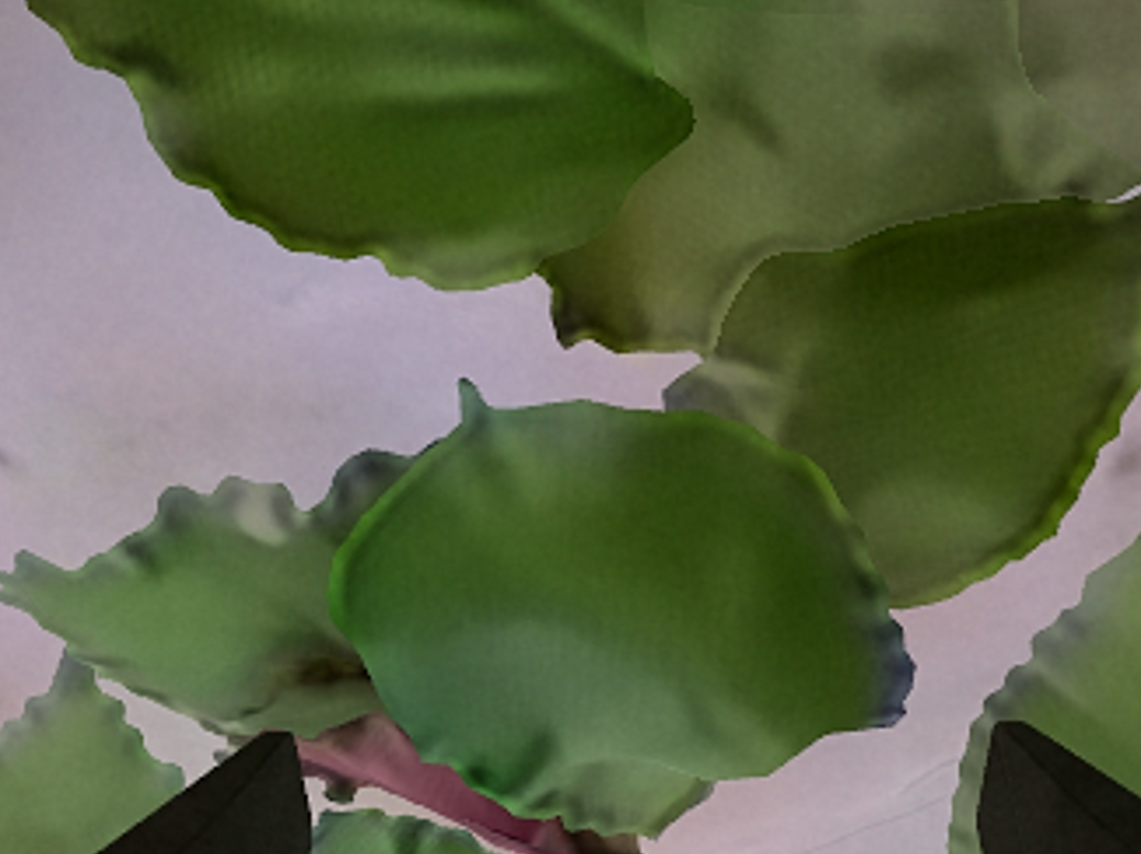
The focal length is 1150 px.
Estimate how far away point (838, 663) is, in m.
0.12
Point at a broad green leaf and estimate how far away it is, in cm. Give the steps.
Position in the image: (586, 579)
Endpoints: (329, 579), (912, 658)
Size in the image = √((912 - 329)² + (658 - 579)²) = 588 px
True size ≈ 6.0 cm
Depth = focal length · true size / size in the image = 1150 · 6.0 / 588 = 11.7 cm
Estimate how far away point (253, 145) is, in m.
0.11
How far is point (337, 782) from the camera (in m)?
0.17
